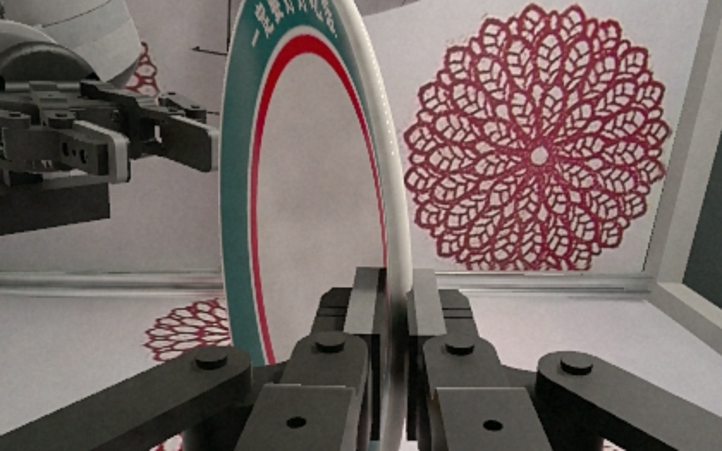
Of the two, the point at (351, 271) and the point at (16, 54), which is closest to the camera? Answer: The point at (351, 271).
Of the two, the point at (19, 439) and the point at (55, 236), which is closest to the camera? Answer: The point at (19, 439).
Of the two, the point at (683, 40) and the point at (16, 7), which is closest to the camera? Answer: The point at (16, 7).
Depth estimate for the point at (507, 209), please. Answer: 0.953 m.
